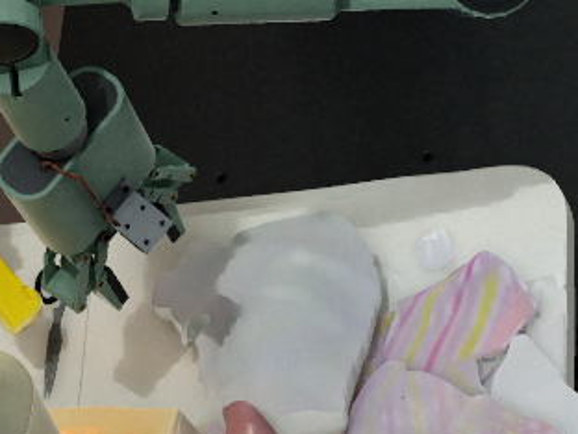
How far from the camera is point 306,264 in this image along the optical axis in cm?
240.1

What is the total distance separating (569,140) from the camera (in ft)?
9.470

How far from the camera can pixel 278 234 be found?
2433 mm

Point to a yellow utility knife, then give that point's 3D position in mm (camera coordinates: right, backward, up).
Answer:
(26, 306), at (-184, -2423, -63)

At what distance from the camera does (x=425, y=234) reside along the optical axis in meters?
2.436

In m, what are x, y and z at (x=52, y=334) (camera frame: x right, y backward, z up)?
(-0.171, -2.499, -0.085)

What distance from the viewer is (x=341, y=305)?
2.388 m

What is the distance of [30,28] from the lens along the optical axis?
203.5 cm

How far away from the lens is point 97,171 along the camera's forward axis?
7.194ft

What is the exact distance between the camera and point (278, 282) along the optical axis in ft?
7.857

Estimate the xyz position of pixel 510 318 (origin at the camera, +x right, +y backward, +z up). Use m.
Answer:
(0.152, -2.370, -0.070)

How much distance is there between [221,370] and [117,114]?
0.281 meters

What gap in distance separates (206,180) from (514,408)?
0.707 m

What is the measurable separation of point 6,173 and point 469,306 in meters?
0.378
